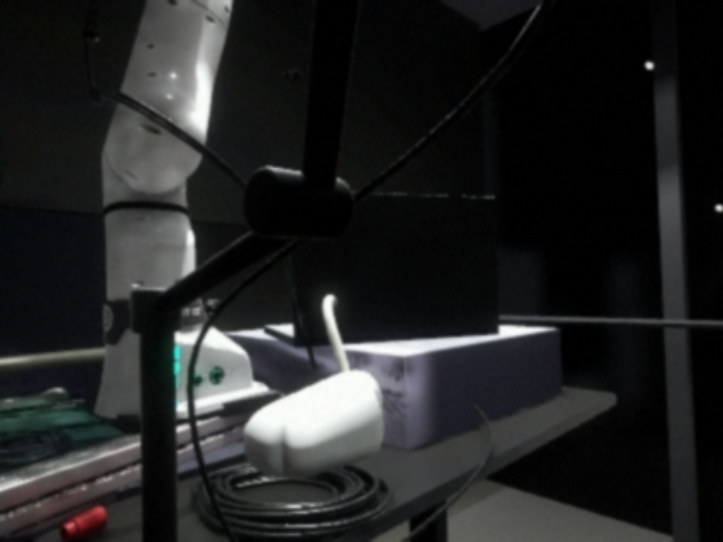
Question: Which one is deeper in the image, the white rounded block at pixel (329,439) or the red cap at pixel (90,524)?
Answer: white rounded block

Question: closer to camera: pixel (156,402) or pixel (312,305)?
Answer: pixel (156,402)

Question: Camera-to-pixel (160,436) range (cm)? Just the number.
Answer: 31.0

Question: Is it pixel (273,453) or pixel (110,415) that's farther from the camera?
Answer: pixel (110,415)

